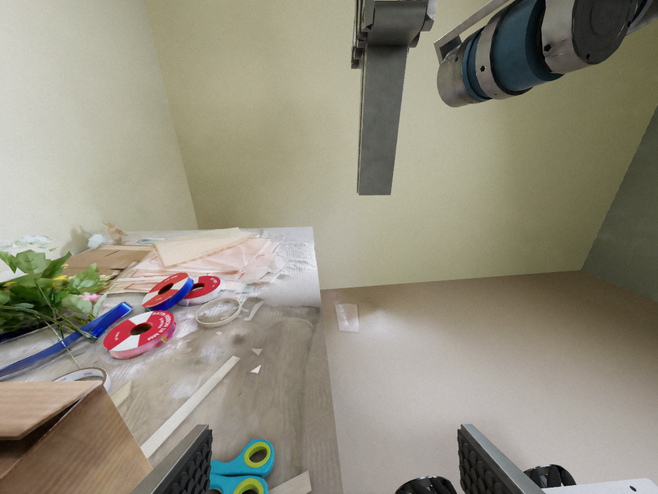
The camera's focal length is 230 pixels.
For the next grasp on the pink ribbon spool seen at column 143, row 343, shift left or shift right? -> Left.
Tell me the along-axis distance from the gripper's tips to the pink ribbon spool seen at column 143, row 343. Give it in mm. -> About 250 millimeters.
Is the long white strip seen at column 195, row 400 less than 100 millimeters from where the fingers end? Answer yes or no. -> No.
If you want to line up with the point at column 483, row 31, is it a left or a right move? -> Right.
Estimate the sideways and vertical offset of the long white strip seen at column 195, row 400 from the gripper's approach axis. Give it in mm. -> 167 millimeters to the left and 84 millimeters down.
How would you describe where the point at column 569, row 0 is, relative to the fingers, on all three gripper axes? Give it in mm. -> 165 millimeters to the right, 258 millimeters up and 24 millimeters forward.
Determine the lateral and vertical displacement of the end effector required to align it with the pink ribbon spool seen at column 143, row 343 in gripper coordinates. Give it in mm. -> 283 millimeters to the left and 34 millimeters down.
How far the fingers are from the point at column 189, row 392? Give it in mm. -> About 285 millimeters.
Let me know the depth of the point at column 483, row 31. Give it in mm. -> About 218 millimeters.
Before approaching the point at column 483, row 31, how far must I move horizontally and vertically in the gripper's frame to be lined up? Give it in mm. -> 145 millimeters to the right and 298 millimeters up.
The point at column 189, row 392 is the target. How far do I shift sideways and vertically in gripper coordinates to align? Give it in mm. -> 182 millimeters to the left and 81 millimeters down.
